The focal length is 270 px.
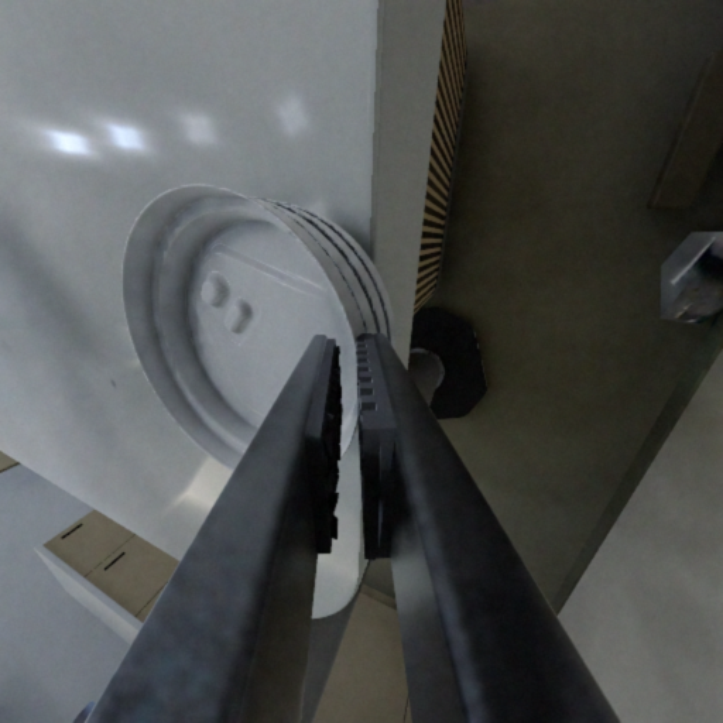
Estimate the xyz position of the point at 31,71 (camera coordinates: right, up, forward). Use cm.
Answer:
(-15.8, 13.9, 13.1)

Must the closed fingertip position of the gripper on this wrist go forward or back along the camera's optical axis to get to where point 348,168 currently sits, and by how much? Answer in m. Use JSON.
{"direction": "forward", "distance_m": 0.022}

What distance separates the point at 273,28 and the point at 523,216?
105.4 centimetres

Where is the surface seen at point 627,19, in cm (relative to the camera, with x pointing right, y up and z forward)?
(65.8, 84.7, 67.7)

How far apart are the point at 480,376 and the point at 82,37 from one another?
46.69 inches

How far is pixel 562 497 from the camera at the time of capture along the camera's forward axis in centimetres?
121.7

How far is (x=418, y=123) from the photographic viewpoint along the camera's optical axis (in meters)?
0.124

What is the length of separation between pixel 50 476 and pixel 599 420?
151.1 cm

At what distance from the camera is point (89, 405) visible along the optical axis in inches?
10.05

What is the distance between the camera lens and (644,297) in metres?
0.859

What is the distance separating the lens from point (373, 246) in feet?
0.334

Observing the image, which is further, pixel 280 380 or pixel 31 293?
pixel 31 293

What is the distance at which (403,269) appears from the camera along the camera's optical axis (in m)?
0.144

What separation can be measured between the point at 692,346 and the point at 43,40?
1.396 m

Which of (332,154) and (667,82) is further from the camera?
(667,82)

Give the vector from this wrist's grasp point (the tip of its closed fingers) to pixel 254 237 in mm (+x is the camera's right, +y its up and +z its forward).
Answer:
(-31, 43, 14)

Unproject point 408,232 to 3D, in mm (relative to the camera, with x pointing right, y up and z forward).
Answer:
(24, 67, 141)

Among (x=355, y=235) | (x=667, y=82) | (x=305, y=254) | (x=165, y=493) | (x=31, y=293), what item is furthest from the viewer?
(x=667, y=82)

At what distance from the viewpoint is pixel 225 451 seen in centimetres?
10.9

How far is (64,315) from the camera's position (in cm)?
20.9

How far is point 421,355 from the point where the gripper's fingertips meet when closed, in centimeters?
109.7

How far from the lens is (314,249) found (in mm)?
62

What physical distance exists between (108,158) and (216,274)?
10.7 cm

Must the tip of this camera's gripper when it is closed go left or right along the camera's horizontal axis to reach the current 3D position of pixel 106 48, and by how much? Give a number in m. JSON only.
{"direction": "left", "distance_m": 0.101}

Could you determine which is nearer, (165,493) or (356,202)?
(356,202)

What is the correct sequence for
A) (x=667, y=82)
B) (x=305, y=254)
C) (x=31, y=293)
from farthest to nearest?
(x=667, y=82), (x=31, y=293), (x=305, y=254)

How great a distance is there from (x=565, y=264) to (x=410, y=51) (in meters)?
1.060
